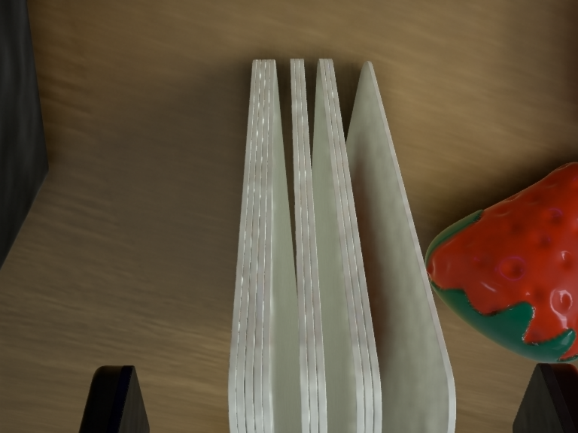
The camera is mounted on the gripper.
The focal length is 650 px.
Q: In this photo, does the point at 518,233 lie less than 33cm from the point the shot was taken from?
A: Yes.
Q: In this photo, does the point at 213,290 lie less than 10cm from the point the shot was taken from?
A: No.
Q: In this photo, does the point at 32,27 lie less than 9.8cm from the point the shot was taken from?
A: No.
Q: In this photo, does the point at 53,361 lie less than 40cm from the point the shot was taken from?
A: Yes.
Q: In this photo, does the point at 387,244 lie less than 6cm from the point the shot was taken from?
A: No.
